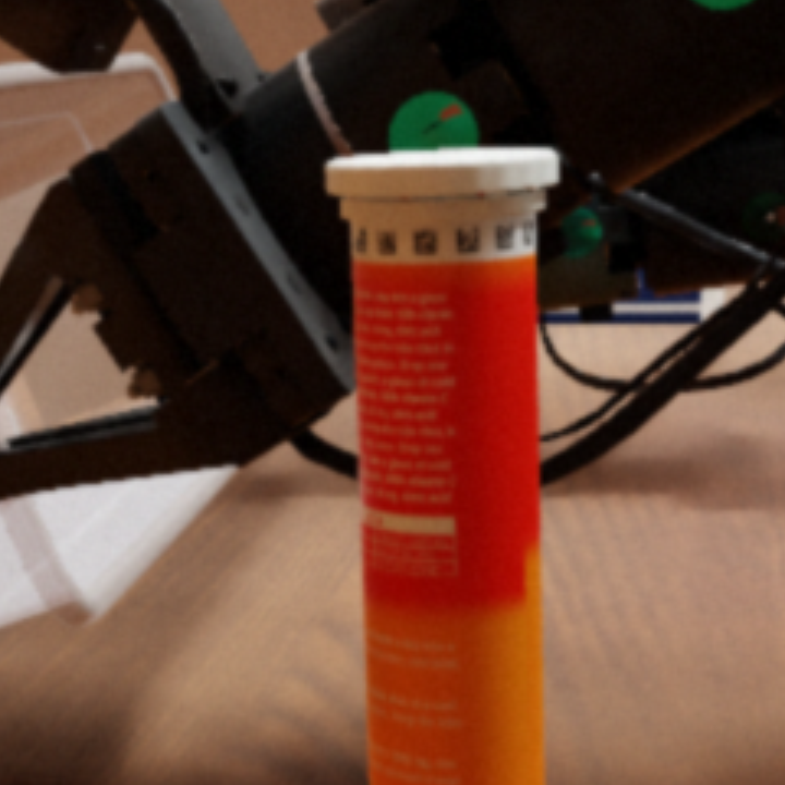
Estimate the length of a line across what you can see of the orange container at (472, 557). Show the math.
Real span ~ 2.7 cm
Edges: (363, 627), (542, 624)
Span in the image = sqrt((542 - 363)**2 + (627 - 624)**2) = 179 px
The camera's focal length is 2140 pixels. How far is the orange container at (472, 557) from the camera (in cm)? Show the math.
Depth = focal length * real span / span in the image = 2140 * 2.7 / 179 = 32.3 cm
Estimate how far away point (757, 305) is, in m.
0.416
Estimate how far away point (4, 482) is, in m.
0.460
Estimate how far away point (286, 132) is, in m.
0.417
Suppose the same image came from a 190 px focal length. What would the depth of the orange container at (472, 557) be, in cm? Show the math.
Depth = focal length * real span / span in the image = 190 * 2.7 / 179 = 2.9 cm
